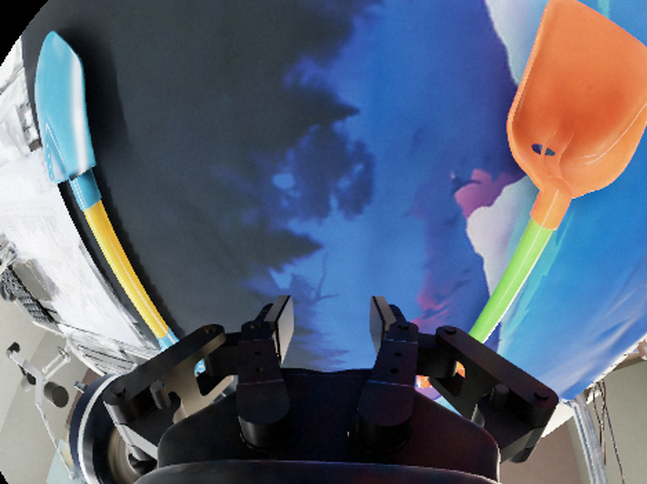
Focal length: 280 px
Query: What direction, left or right, puts the gripper in line with point (363, 308)?
Result: right
Query: Lateral shift needed to align the end effector with point (282, 268)? Measure in cm. Leave out the unit. Count right as positive.
Result: -4.1
Query: On which side, left or right, of the fingers is point (91, 182)?
Result: left
Query: Based on the wrist camera, what up or down move of the end effector aligns it with point (282, 268)? Measure in cm. Leave out the unit. Positive means up.
Result: 0.8
Query: Determine the axial distance between the fingertips and point (282, 268). Measure in cm. Leave out the unit.
Result: 7.5
